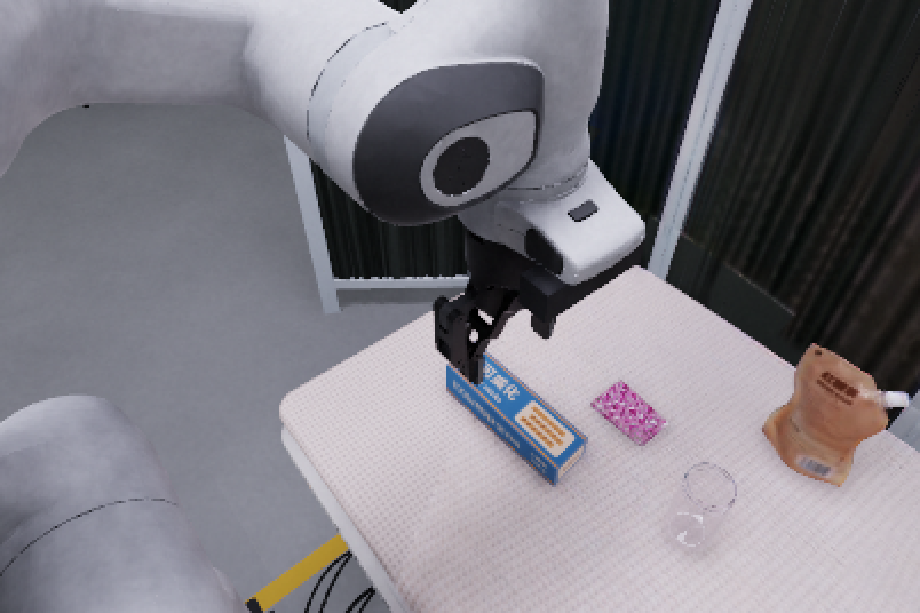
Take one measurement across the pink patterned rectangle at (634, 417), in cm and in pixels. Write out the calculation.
Physical span ≈ 8.4 cm
Edges: (606, 390), (653, 434)
Apparent span = sqrt((653 - 606)^2 + (434 - 390)^2) = 64 px
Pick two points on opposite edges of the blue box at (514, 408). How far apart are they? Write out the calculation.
Physical span ≈ 7.8 cm
Edges: (494, 433), (532, 389)
Apparent span = sqrt((532 - 494)^2 + (433 - 389)^2) = 58 px
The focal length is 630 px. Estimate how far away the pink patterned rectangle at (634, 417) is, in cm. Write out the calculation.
Distance = focal length * physical span / apparent span = 630 * 8.4 / 64 = 82.7 cm
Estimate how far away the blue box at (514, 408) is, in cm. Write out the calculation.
Distance = focal length * physical span / apparent span = 630 * 7.8 / 58 = 84.7 cm
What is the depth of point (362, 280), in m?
1.952
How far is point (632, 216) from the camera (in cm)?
39.3
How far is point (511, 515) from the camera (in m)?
0.763
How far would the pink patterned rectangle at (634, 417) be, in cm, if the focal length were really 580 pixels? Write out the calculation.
Distance = focal length * physical span / apparent span = 580 * 8.4 / 64 = 76.1 cm
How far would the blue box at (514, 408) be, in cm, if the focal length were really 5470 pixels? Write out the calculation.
Distance = focal length * physical span / apparent span = 5470 * 7.8 / 58 = 735.6 cm
